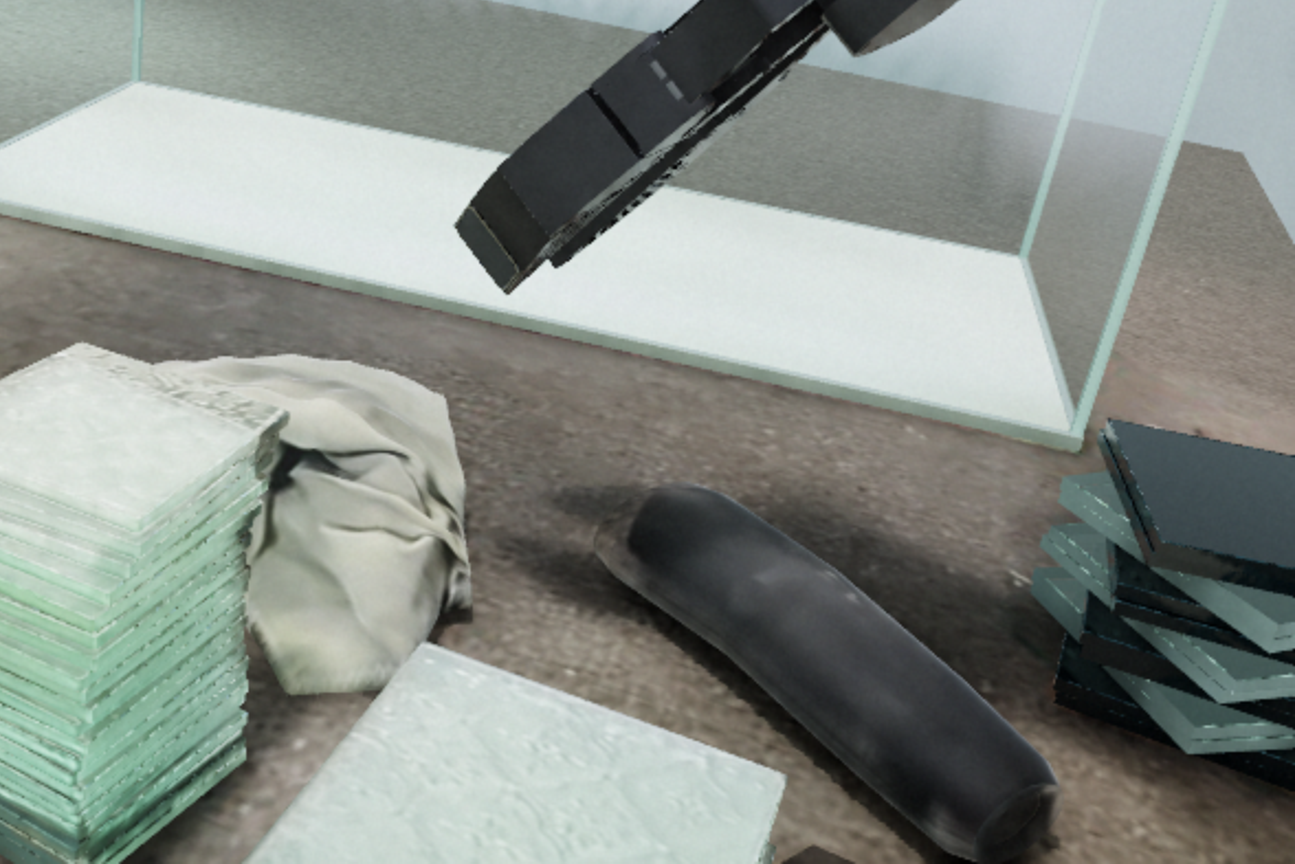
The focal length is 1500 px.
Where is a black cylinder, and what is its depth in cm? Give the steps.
Position in the image: (728, 557)
Endpoints: (634, 497), (1041, 836)
Apparent size = √((1041 − 634)² + (836 − 497)²) = 530 px
True size ≈ 15.9 cm
Distance from the camera = focal length × true size / apparent size = 1500 × 15.9 / 530 = 45.0 cm
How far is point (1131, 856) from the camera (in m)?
0.420
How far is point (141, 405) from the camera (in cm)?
38.4
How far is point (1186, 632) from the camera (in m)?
0.452
